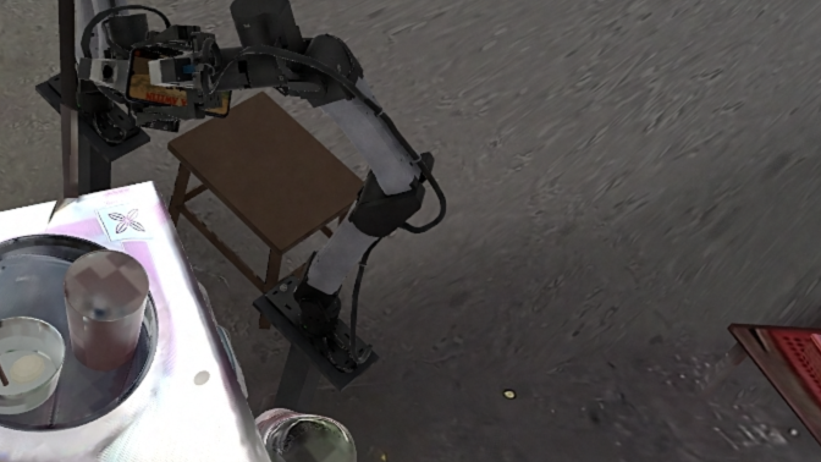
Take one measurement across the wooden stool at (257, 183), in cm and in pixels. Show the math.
True span ≈ 31.5 cm
Opposite edges: (208, 239), (305, 129)
Span in the image = √((305 - 208)² + (239 - 129)²) = 147 px
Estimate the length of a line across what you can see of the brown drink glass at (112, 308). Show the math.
True span ≈ 9.2 cm
Opposite edges: (67, 315), (145, 304)
Span in the image = √((145 - 67)² + (315 - 304)²) = 79 px
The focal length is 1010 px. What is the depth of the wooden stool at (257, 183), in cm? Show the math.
Distance from the camera = focal length × true span / span in the image = 1010 × 31.5 / 147 = 216.4 cm
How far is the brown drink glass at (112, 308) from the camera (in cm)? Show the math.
Distance from the camera = focal length × true span / span in the image = 1010 × 9.2 / 79 = 117.6 cm
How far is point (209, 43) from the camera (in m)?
1.29
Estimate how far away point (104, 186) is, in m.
2.10
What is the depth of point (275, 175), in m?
2.07
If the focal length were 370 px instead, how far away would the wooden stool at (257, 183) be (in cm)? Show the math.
Distance from the camera = focal length × true span / span in the image = 370 × 31.5 / 147 = 79.3 cm
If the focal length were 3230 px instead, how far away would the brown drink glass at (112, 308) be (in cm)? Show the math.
Distance from the camera = focal length × true span / span in the image = 3230 × 9.2 / 79 = 376.2 cm
